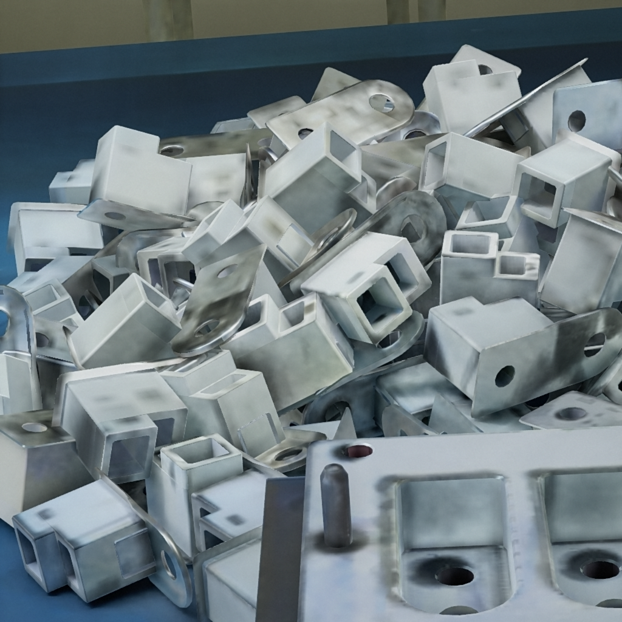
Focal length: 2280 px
(1) Give the 3D distance separating the loose white housing @ (91, 522) and point (106, 511).
Solution: 5 millimetres
(2) What's the z-distance of point (346, 123) from the camera?
Solution: 635 millimetres
(3) Seen from the camera, which is farther off, the loose white housing @ (91, 522) or point (509, 59)?
Solution: Point (509, 59)
(4) Guess how far point (202, 522) is from the lens.
Solution: 500 millimetres
(5) Camera distance of point (105, 374)?
Solution: 536 millimetres
